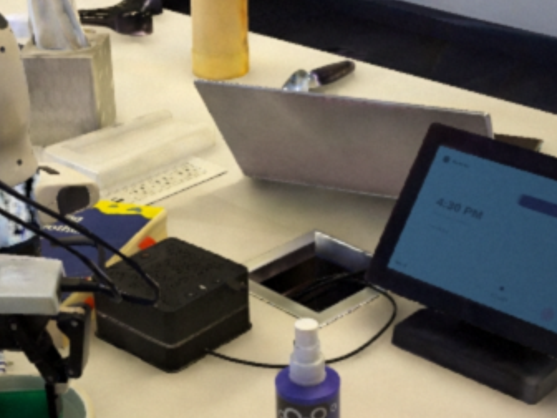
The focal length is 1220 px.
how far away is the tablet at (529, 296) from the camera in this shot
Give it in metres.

1.14 m.

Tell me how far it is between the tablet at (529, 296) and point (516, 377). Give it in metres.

0.08 m.

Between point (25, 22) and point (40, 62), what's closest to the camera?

Point (40, 62).

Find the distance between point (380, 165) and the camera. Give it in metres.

1.46 m.

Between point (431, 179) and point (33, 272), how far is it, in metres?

0.49 m.

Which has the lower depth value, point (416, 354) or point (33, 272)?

Point (33, 272).

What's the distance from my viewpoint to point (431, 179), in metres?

1.24 m.

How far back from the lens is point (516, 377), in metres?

1.14 m.

